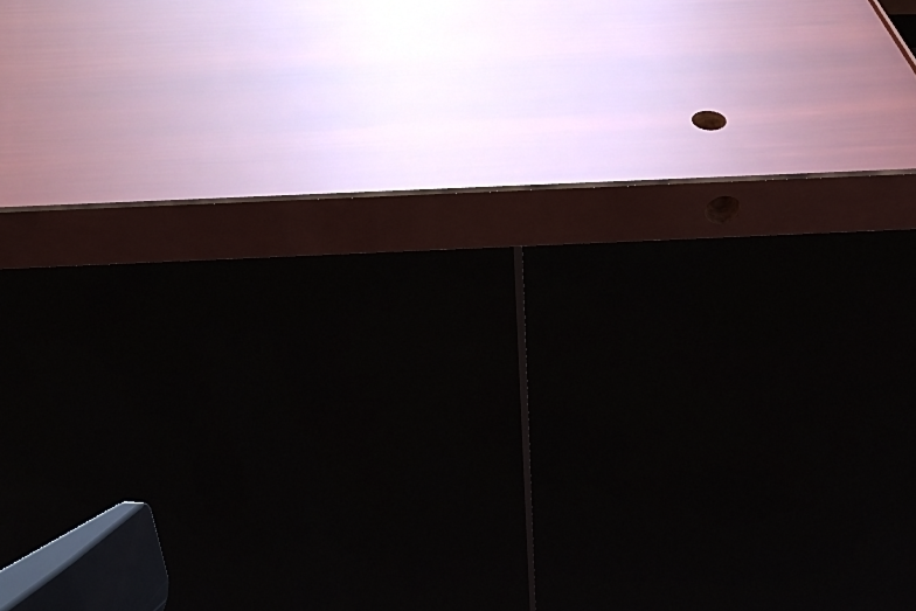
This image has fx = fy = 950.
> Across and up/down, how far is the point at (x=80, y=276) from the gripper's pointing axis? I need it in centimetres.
24.5 centimetres left, then 14.2 centimetres down
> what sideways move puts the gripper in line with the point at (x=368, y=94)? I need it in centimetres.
5.3 centimetres left
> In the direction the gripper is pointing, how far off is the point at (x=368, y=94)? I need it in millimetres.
138 millimetres
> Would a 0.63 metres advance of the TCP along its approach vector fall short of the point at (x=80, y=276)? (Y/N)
N
